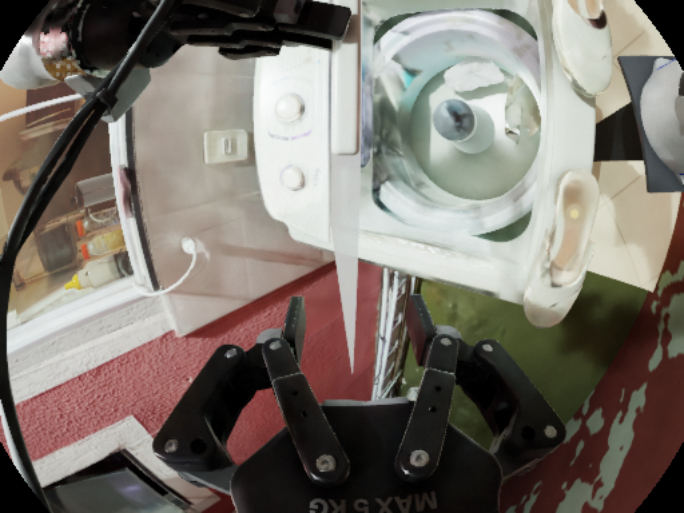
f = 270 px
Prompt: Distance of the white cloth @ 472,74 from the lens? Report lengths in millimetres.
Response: Seen from the camera, the white cloth @ 472,74 lies at a depth of 548 millimetres.

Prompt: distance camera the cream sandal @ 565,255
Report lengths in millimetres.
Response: The cream sandal @ 565,255 has a depth from the camera of 301 millimetres.

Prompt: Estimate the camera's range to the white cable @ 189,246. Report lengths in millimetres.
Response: Measured from the camera, the white cable @ 189,246 is 524 millimetres away.

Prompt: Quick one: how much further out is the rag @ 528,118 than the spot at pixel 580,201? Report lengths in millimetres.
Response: The distance from the camera to the rag @ 528,118 minus the distance to the spot at pixel 580,201 comes out to 233 millimetres.

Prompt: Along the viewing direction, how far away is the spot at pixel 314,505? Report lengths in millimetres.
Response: Judging by eye, the spot at pixel 314,505 is 49 millimetres from the camera.

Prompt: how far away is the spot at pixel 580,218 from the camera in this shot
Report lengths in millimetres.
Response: The camera is separated from the spot at pixel 580,218 by 259 millimetres.

